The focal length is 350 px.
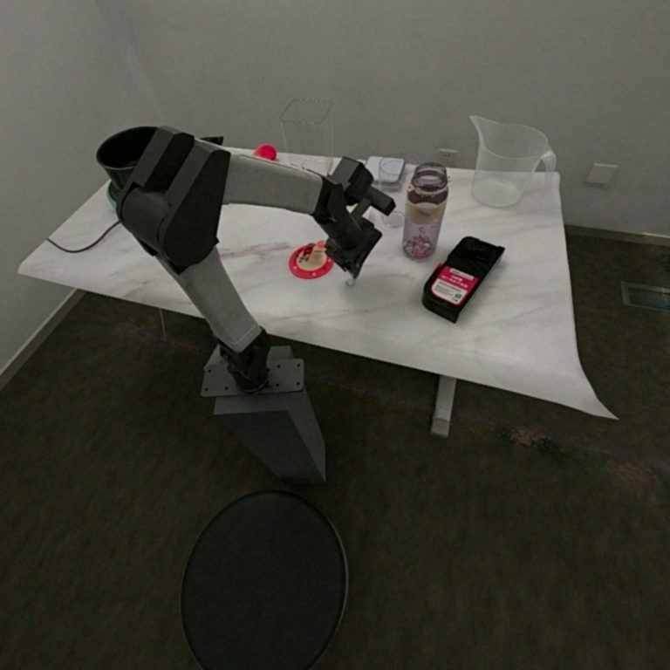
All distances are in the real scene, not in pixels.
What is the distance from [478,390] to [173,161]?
132.6 centimetres

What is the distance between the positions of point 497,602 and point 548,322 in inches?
34.54

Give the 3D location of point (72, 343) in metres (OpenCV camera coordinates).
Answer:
(-1.254, 0.040, 1.684)

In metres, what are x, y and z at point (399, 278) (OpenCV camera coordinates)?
(0.146, -0.128, 0.803)

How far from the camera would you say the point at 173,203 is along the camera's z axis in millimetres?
343

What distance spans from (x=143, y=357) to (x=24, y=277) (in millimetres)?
627

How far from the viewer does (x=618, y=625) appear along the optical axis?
988 millimetres

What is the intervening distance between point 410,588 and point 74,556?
111.6cm

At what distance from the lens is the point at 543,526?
3.710 feet

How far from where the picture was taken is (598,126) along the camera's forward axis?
1.419 meters

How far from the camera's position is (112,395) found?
4.962 feet

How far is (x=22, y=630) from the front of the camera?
1.089 metres

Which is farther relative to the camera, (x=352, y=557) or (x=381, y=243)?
(x=352, y=557)

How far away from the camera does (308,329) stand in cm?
75.5

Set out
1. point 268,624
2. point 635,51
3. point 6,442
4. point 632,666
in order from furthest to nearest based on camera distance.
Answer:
point 6,442 > point 635,51 > point 632,666 > point 268,624

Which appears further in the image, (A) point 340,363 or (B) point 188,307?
(A) point 340,363

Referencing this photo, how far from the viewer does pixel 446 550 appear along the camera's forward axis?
111.7 centimetres
